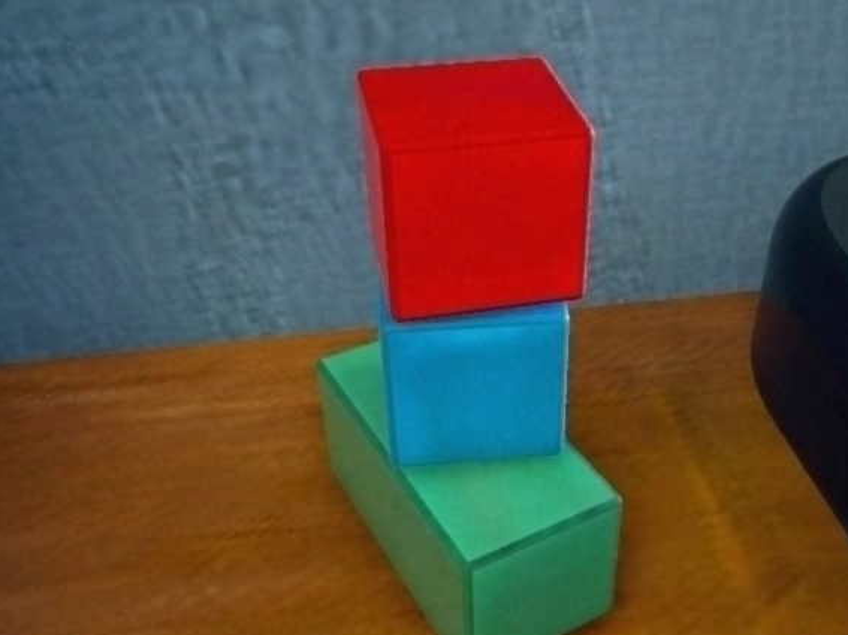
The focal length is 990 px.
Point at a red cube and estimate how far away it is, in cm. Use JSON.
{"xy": [483, 242], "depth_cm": 14.2}
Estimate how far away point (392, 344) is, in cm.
14.9
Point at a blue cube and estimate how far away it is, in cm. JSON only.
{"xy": [518, 392], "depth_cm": 15.8}
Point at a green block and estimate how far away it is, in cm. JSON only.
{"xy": [522, 590], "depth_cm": 15.9}
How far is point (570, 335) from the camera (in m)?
0.248
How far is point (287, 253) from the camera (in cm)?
23.6
